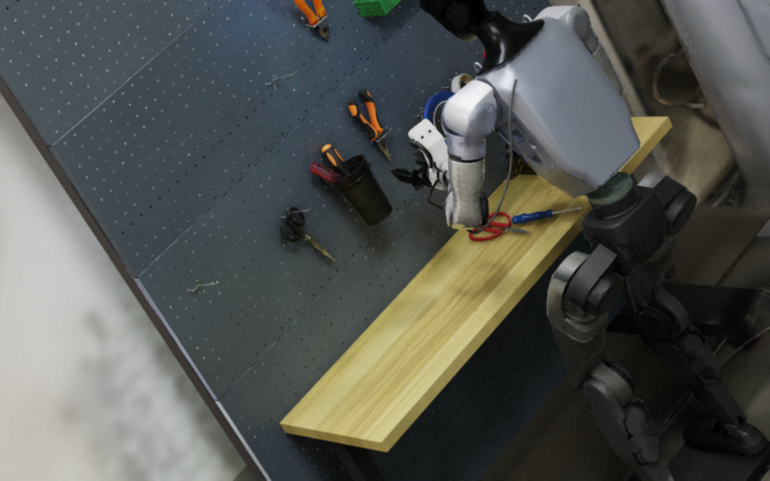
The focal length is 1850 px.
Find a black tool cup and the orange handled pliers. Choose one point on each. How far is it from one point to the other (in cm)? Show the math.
Black tool cup: at (369, 204), depth ≈ 358.1 cm
Orange handled pliers: at (321, 10), depth ≈ 356.3 cm
Gap across the image ≈ 38.3 cm
Depth gap = 358.1 - 356.3 = 1.8 cm
Straight-line distance = √(gap across the image² + depth gap²) = √(38.3² + 1.8²) = 38.3 cm
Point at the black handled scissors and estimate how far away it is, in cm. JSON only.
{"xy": [296, 239], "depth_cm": 355.4}
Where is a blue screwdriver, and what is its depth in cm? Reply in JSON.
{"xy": [538, 216], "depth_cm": 374.1}
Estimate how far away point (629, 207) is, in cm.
331.0
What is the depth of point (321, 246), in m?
3.608
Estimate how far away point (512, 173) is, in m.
3.694
